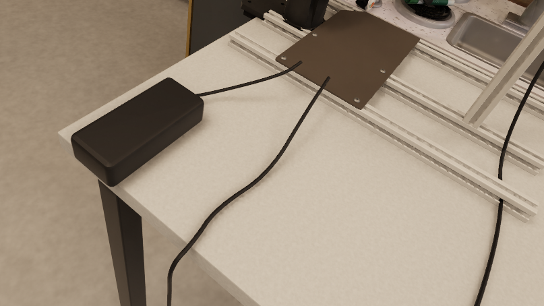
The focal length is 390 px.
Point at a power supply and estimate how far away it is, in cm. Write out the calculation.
Location: (146, 112)
Edge pixels: (85, 166), (187, 89)
Apparent span = sqrt((187 - 85)^2 + (166 - 89)^2) = 128 px
Real span ≈ 13.0 cm
Distance from the camera = focal length * real span / apparent span = 390 * 13.0 / 128 = 39.6 cm
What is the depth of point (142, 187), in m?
0.379
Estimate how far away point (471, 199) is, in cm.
43.9
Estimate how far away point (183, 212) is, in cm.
36.7
